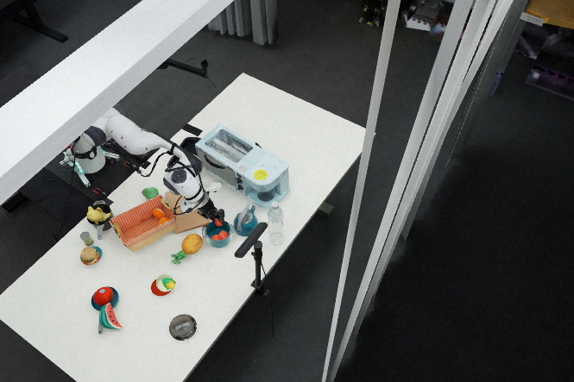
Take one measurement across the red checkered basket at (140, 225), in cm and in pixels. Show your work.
Actual size: about 19.2 cm
Edge pixels: (135, 206), (154, 241)
Size in the image = sqrt((154 - 135)^2 + (241 - 206)^2) = 40 px
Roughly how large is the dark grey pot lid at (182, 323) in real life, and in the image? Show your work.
Actual size: about 11.3 cm
Edge pixels: (182, 313), (182, 340)
Size in the image = 340 - 313 = 27 px
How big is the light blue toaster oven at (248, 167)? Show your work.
Actual size: about 49.7 cm
Edge pixels: (203, 137), (287, 194)
Size in the image = sqrt((287 - 203)^2 + (194 - 137)^2) = 102 px
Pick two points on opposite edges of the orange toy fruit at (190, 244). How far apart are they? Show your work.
Actual size: about 16.8 cm
Edge pixels: (173, 262), (200, 235)
Size in the image = sqrt((200 - 173)^2 + (262 - 235)^2) = 38 px
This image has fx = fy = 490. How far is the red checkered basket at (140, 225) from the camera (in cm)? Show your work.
Depth = focal length * actual size / size in the image = 490 * 19.2 / 40 = 235.2 cm
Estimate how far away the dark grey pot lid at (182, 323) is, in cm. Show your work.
Depth = focal length * actual size / size in the image = 490 * 11.3 / 27 = 205.1 cm
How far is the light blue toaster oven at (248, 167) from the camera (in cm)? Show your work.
Depth = focal length * actual size / size in the image = 490 * 49.7 / 102 = 238.8 cm
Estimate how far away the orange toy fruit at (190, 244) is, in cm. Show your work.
Depth = focal length * actual size / size in the image = 490 * 16.8 / 38 = 216.6 cm
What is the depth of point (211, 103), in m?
2.816
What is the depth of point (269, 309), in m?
2.911
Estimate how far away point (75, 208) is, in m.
2.473
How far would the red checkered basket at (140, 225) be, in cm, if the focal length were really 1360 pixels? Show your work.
Depth = focal length * actual size / size in the image = 1360 * 19.2 / 40 = 652.8 cm
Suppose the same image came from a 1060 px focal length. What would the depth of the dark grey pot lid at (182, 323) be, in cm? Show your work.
Depth = focal length * actual size / size in the image = 1060 * 11.3 / 27 = 443.6 cm
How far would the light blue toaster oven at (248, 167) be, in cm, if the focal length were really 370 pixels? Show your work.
Depth = focal length * actual size / size in the image = 370 * 49.7 / 102 = 180.3 cm
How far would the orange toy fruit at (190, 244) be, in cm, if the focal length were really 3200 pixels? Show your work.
Depth = focal length * actual size / size in the image = 3200 * 16.8 / 38 = 1414.7 cm
